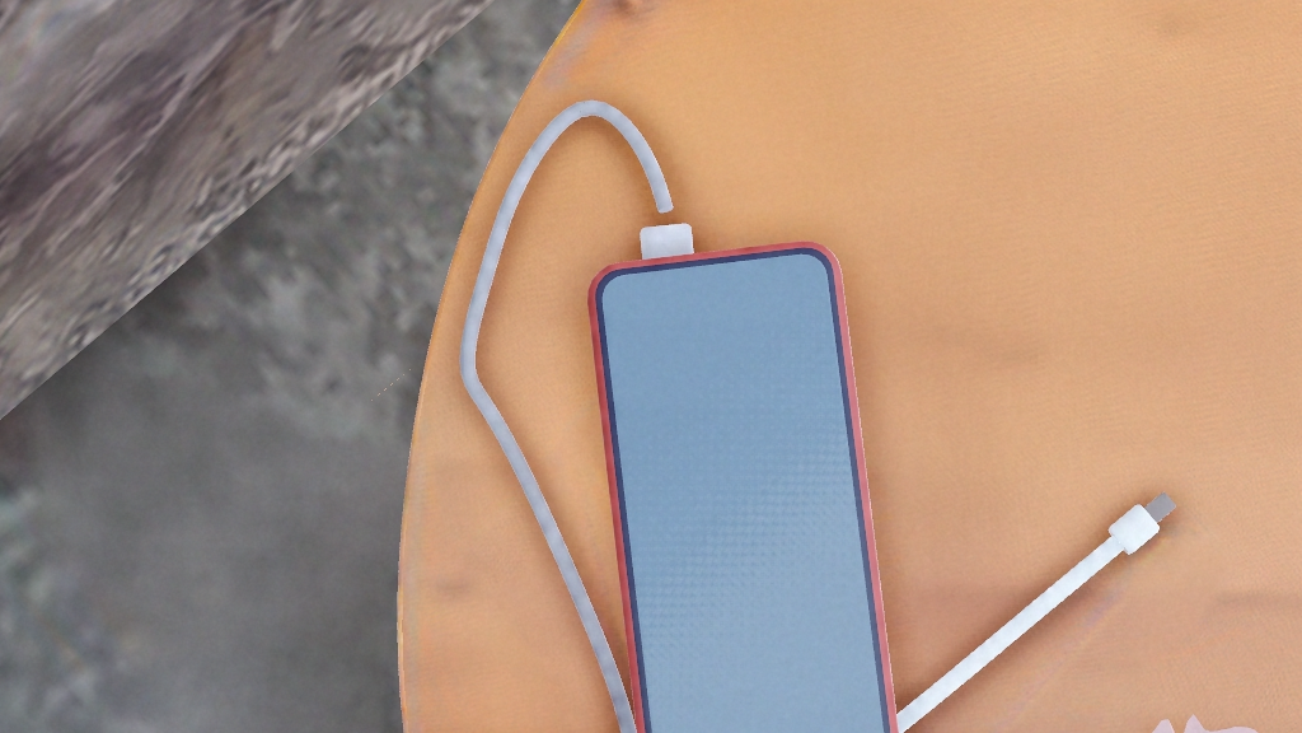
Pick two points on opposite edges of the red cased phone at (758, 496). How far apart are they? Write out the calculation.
Actual size ≈ 7.8 cm
Edge pixels: (611, 514), (868, 484)
Size in the image = √((868 − 611)² + (514 − 484)²) = 259 px
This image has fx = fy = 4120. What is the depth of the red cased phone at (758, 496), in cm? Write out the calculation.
Distance from the camera = focal length × actual size / size in the image = 4120 × 7.8 / 259 = 124.1 cm
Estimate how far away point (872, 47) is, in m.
1.304
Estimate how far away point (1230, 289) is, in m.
1.291
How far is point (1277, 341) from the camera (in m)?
1.288
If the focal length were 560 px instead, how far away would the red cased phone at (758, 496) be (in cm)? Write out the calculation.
Distance from the camera = focal length × actual size / size in the image = 560 × 7.8 / 259 = 16.9 cm
